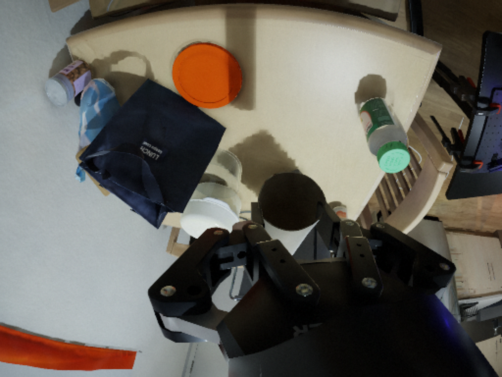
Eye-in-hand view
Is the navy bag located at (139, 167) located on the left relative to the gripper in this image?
yes

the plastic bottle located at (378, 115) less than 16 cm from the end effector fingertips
no

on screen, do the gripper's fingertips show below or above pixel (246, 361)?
above

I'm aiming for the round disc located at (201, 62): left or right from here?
left

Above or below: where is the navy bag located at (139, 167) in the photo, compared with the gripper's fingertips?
above

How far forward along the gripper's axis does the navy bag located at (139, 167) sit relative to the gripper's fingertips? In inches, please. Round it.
9 in

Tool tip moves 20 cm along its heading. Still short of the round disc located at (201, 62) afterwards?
yes

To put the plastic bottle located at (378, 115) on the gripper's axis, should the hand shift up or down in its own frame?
up

